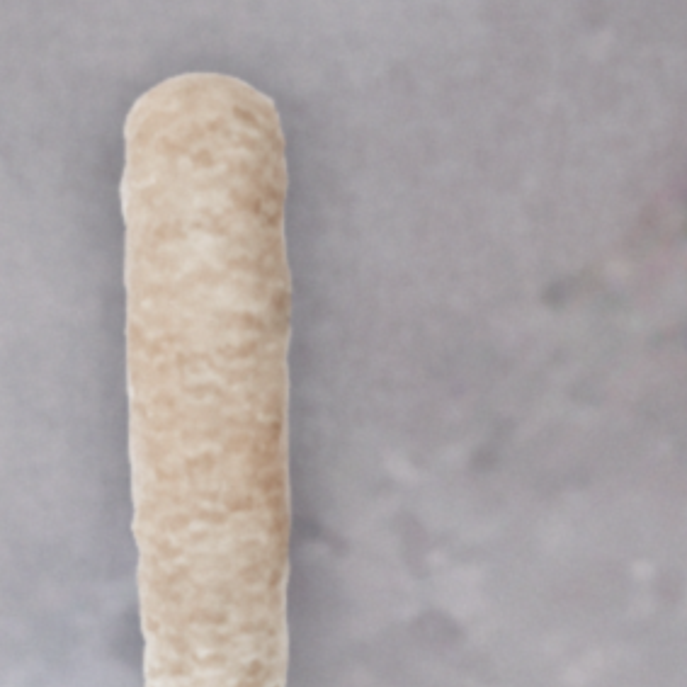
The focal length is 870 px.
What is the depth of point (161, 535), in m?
0.132
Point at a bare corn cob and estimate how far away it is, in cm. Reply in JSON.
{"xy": [205, 195], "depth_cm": 12.1}
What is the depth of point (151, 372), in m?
0.127
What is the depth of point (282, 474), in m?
0.135
